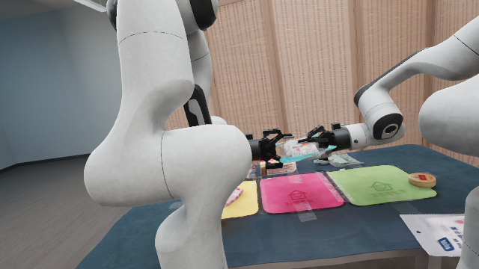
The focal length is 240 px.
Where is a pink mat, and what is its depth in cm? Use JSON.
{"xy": [269, 199], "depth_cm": 90.9}
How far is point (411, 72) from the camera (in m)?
0.70
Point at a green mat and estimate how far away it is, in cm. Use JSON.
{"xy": [381, 184], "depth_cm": 89.7}
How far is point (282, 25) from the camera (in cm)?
151.9
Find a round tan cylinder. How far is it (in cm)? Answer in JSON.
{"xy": [426, 181], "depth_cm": 81.6}
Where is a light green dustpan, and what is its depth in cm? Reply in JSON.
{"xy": [343, 159], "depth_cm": 114.2}
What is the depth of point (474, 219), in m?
0.36
